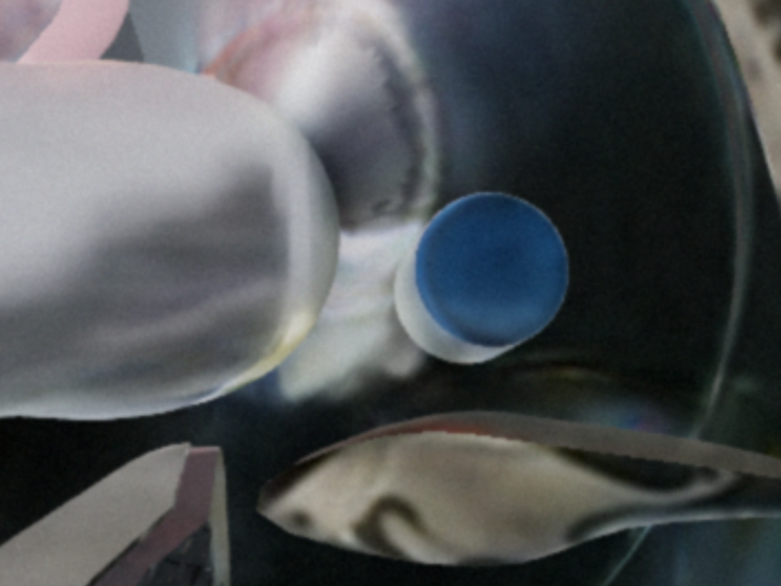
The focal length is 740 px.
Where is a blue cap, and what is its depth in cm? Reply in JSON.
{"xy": [487, 253], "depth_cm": 18.7}
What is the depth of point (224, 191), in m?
0.19
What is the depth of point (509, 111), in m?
0.27
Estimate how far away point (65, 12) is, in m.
0.19
